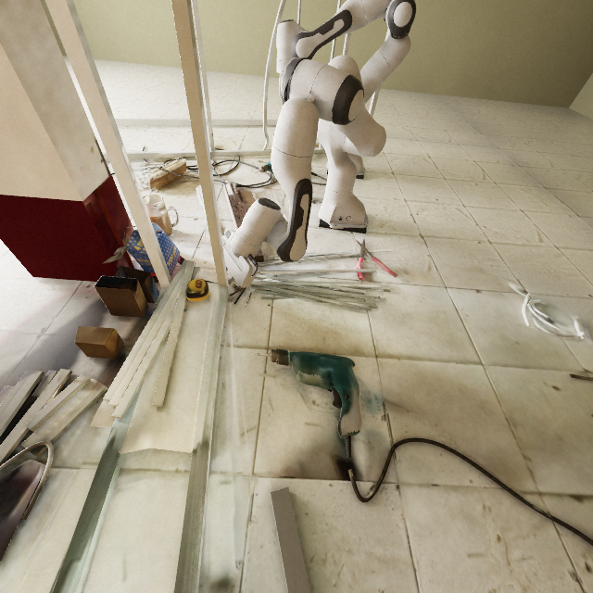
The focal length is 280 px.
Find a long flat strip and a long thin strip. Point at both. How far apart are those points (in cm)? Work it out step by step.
Long flat strip: at (176, 415), depth ≈ 61.6 cm
Long thin strip: at (132, 392), depth ≈ 63.1 cm
Offset across the image ≈ 11.6 cm
Depth offset = 63.1 - 61.6 = 1.5 cm
Straight-line distance = √(offset across the image² + depth offset²) = √(11.6² + 1.5²) = 11.7 cm
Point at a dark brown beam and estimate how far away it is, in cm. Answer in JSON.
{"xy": [239, 215], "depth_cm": 116.4}
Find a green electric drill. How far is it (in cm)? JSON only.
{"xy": [344, 392], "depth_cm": 66.7}
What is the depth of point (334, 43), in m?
1.341
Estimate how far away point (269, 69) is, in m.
1.337
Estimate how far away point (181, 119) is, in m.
1.843
